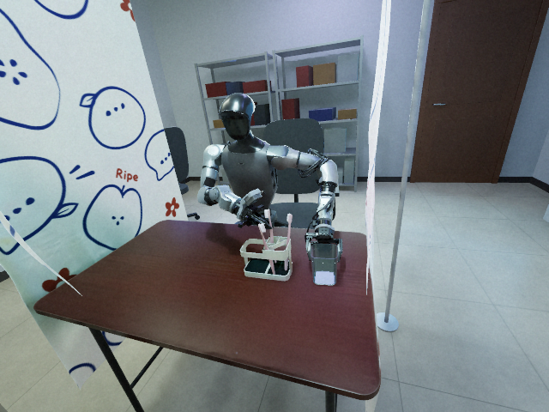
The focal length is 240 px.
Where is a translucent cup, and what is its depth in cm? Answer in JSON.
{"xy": [328, 262], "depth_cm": 67.0}
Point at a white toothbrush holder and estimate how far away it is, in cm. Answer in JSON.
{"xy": [261, 266], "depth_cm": 80.4}
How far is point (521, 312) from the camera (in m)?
1.398
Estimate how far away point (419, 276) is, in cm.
173.2
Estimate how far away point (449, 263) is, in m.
1.825
